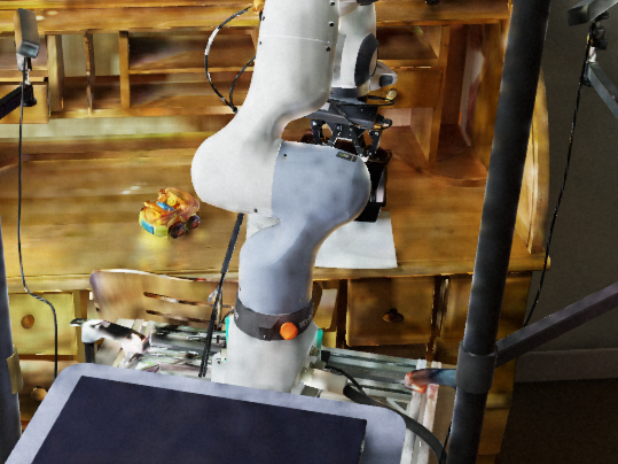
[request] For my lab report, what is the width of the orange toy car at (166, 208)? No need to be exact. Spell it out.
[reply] twelve centimetres
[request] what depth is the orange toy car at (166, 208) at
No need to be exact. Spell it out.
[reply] two hundred twenty-five centimetres
